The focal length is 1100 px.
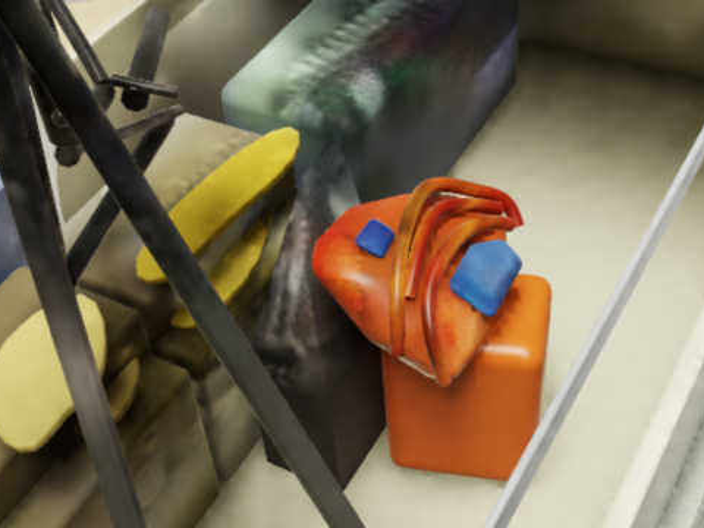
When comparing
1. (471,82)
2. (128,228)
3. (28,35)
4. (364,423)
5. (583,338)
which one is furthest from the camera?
(471,82)

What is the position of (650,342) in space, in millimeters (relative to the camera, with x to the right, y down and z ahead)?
(162, 43, 603)

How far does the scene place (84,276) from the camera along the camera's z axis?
49.1 cm

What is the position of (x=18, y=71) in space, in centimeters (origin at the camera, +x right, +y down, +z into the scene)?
(-9.8, -5.6, 31.9)

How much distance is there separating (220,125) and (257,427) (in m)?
0.156

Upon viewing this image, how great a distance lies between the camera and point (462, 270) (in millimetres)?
464

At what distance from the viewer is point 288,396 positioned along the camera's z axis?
510 millimetres

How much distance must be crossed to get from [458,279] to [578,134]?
1.020 ft

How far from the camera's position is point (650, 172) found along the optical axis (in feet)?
2.313

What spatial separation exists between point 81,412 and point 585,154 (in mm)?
483

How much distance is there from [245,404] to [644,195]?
29.8 cm

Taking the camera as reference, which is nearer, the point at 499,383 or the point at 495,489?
the point at 499,383

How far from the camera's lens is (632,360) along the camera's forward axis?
0.595 metres

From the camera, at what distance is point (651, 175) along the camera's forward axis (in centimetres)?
70.3

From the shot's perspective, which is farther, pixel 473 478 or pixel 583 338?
pixel 583 338

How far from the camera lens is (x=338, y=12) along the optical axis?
64.1cm

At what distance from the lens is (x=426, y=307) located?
0.447m

